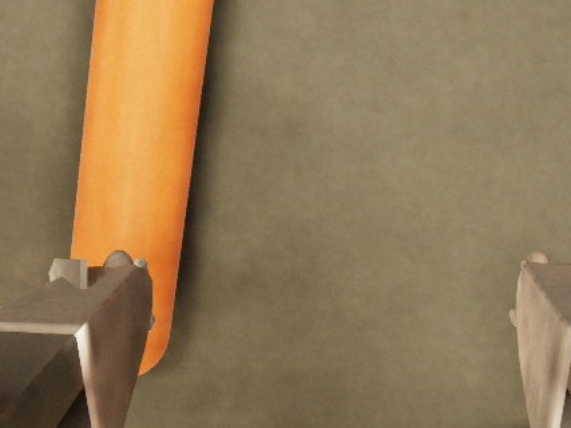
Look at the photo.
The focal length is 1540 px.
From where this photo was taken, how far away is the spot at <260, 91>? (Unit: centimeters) It's about 28.3 centimeters away.
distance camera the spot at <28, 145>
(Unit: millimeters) Depth: 290 millimeters.
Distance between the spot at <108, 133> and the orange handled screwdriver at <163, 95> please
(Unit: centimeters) Estimated: 1.2 centimeters.
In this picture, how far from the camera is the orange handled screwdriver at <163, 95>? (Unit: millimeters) About 263 millimeters from the camera.
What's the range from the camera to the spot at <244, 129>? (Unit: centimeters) Looks like 28.6 centimeters.
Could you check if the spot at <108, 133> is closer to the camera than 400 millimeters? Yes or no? Yes.
